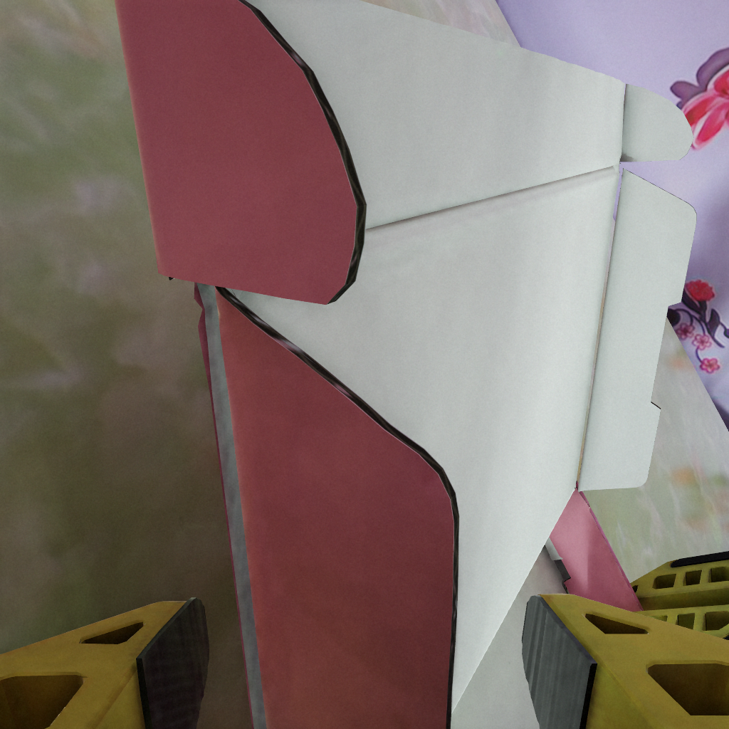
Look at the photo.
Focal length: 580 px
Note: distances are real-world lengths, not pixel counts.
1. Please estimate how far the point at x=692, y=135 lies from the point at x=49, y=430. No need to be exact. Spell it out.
Twenty-one centimetres.
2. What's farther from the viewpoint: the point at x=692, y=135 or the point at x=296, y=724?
The point at x=692, y=135.
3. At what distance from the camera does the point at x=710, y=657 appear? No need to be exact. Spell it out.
Seven centimetres.
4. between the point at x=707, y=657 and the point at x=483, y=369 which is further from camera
The point at x=483, y=369.
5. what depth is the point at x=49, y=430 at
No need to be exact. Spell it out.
Fourteen centimetres.
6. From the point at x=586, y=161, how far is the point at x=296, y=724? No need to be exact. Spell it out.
Fifteen centimetres.
